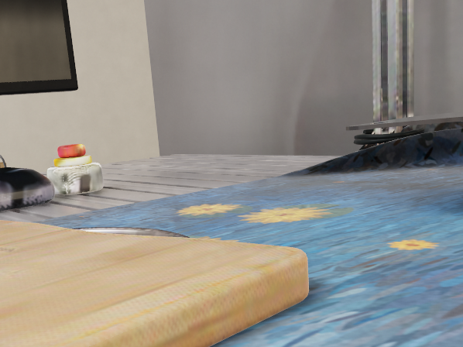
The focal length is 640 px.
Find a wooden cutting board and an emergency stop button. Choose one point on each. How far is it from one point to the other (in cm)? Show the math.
Wooden cutting board: pixel (114, 307), depth: about 17.8 cm
Emergency stop button: pixel (73, 161), depth: about 61.9 cm
Gap across the image: about 15.5 cm
Depth gap = 61.9 - 17.8 = 44.1 cm
Straight-line distance = sqrt(gap across the image^2 + depth gap^2) = sqrt(15.5^2 + 44.1^2) = 46.7 cm
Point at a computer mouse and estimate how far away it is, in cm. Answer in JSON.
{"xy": [24, 191], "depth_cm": 55.6}
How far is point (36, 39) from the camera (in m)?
0.837
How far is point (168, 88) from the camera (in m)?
1.105
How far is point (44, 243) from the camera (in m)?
0.283
